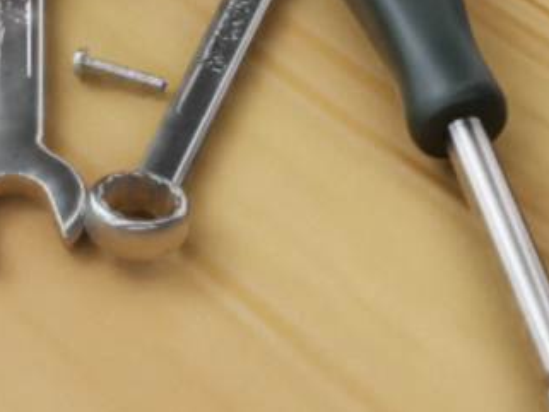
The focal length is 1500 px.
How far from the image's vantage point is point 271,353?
0.26 meters

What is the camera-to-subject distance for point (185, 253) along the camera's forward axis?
268mm

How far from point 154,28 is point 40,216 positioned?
0.187 feet

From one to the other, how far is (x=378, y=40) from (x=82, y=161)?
0.06 m

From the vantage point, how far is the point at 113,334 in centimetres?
25.5

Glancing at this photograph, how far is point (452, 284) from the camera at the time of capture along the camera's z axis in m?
0.27

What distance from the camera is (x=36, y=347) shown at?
0.25m

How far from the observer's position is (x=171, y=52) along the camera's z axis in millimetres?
305

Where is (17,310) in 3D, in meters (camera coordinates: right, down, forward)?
(-0.044, 0.018, 0.256)

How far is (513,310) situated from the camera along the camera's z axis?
255 mm

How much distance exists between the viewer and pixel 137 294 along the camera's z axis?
0.26 meters

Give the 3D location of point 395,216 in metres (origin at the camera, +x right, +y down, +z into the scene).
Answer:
(0.022, 0.002, 0.279)
